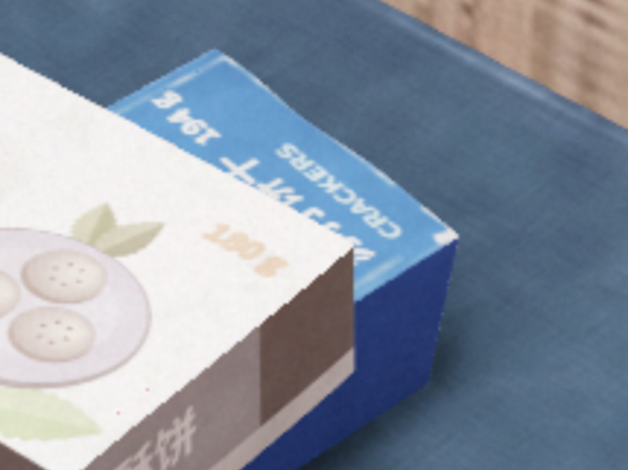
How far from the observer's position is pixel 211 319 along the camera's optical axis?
0.897 metres

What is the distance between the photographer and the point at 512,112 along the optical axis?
1.087 metres

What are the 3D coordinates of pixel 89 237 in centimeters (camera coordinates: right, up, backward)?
(-5.2, -0.1, -91.8)

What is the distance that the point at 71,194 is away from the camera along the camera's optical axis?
3.051ft

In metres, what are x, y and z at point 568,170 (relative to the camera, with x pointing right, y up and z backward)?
(0.068, 0.017, -1.069)

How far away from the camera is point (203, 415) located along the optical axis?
2.929 ft

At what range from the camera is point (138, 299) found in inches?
35.51

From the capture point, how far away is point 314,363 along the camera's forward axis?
0.924m

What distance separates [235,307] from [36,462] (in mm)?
65

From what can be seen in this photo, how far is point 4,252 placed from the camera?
2.998 feet

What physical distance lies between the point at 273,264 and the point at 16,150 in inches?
2.88

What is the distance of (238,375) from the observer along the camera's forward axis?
89.8cm

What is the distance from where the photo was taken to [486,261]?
3.413 feet

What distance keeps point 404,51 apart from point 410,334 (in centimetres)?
14.2

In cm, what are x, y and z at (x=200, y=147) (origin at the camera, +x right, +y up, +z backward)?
(-2.9, 2.2, -100.6)
